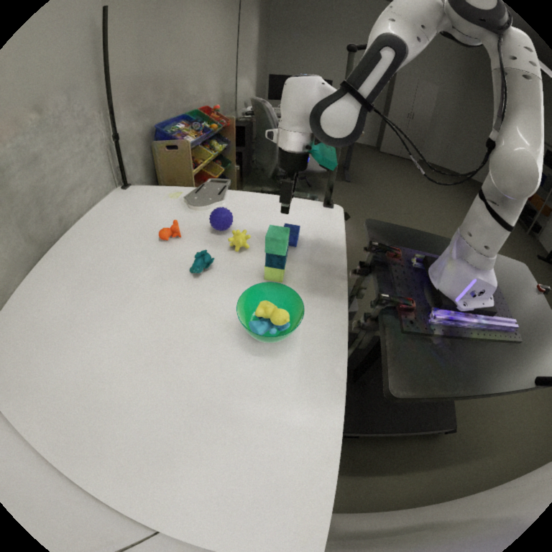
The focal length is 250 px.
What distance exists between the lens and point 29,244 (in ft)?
2.089

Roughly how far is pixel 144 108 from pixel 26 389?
1705 millimetres

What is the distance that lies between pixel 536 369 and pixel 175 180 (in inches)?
79.07

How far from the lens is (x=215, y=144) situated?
1795mm

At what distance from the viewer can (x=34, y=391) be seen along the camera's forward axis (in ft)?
1.239

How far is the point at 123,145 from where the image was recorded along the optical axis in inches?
46.77

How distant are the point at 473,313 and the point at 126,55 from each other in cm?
202.8

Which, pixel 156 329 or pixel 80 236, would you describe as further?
pixel 80 236

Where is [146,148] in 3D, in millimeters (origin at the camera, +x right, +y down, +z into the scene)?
(-922, -912, 1427)

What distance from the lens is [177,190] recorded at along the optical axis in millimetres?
1076

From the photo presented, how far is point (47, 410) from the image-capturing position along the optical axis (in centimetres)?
35.8

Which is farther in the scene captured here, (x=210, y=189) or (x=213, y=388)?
(x=210, y=189)

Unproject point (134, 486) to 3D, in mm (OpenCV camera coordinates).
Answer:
(-283, 420, 301)

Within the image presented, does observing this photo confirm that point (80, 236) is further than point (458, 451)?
No

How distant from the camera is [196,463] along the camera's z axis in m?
0.363

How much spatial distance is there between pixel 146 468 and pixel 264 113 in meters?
2.205

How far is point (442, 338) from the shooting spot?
0.474m
